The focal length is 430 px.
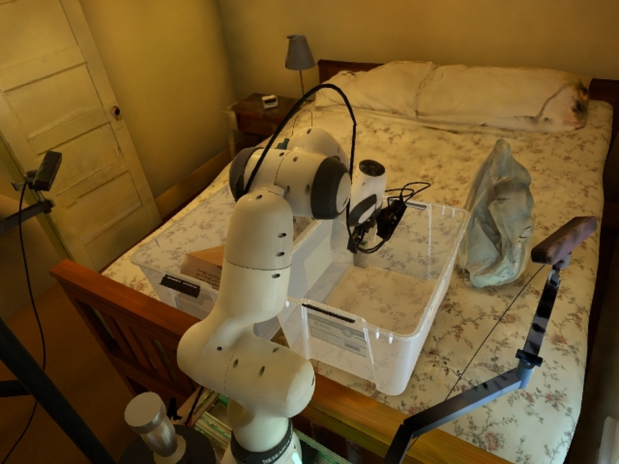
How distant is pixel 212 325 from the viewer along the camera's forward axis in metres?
0.688

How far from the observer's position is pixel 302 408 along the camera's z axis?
0.677 meters

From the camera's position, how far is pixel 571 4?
2129 mm

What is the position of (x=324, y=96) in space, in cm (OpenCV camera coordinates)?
(8.8, -79.9, 251.2)

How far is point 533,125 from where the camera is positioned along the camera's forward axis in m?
2.046

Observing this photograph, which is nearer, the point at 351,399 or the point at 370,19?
the point at 351,399

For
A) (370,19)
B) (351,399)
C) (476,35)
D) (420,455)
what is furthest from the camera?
(370,19)

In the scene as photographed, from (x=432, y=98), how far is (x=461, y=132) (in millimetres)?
248

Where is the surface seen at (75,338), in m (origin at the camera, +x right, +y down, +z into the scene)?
(-1.263, 0.578, 2.308)

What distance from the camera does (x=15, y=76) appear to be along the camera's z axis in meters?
2.052

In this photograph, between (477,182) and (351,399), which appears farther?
(477,182)

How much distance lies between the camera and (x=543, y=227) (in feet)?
4.947

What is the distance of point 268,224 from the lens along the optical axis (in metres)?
0.636

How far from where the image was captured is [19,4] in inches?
78.91

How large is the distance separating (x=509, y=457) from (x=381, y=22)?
2.472 metres

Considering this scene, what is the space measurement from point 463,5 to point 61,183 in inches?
96.29

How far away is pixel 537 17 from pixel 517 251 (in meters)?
1.665

